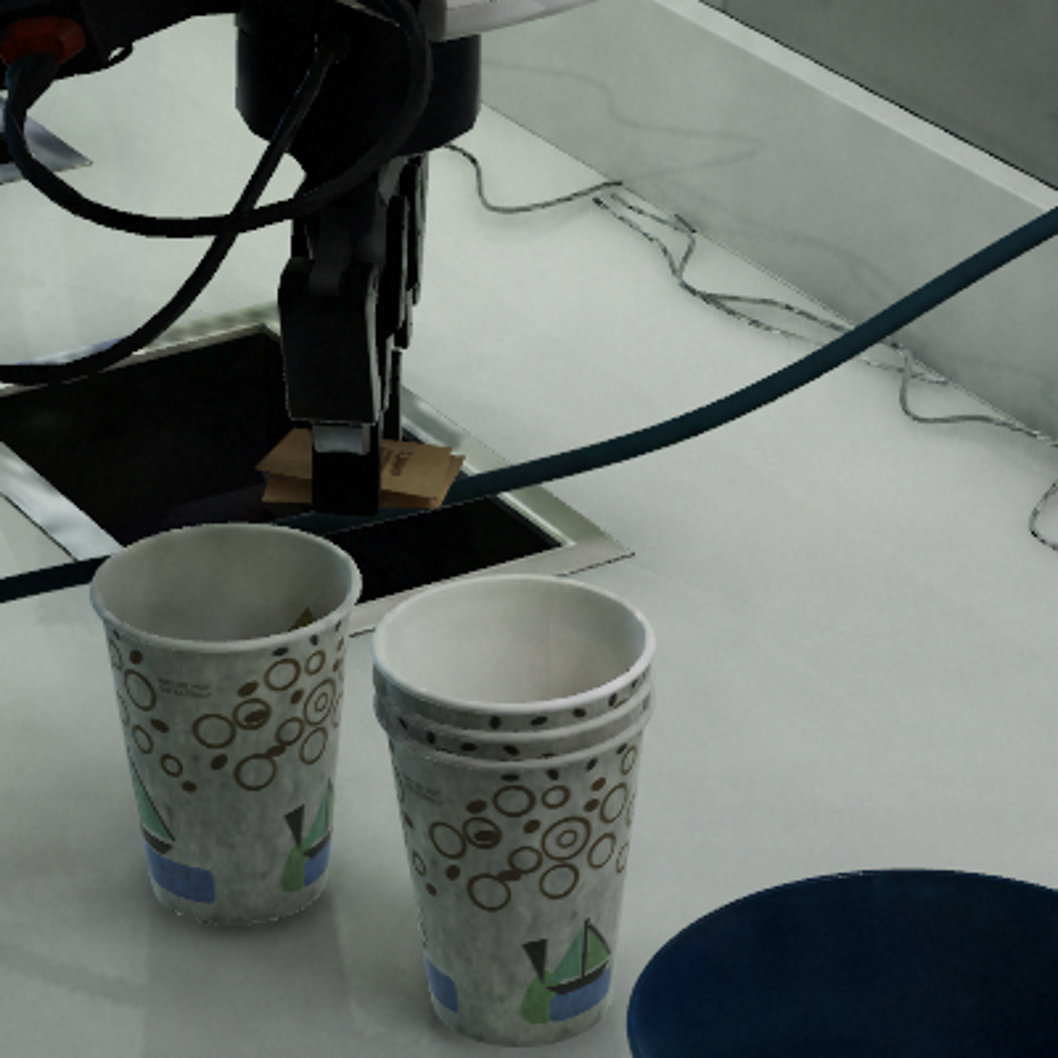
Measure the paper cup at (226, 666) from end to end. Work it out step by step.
Physical size: about 13.5 cm
Edge pixels: (226, 523), (226, 923)
Size in pixels = 923 - 523 = 400 px
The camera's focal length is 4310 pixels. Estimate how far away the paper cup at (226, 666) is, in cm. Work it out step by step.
Depth = focal length * physical size / size in pixels = 4310 * 13.5 / 400 = 145.5 cm
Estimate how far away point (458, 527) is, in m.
1.77
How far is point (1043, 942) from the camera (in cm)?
134.5
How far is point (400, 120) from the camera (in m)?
1.16
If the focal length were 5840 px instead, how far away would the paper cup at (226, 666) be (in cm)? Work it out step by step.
Depth = focal length * physical size / size in pixels = 5840 * 13.5 / 400 = 197.1 cm
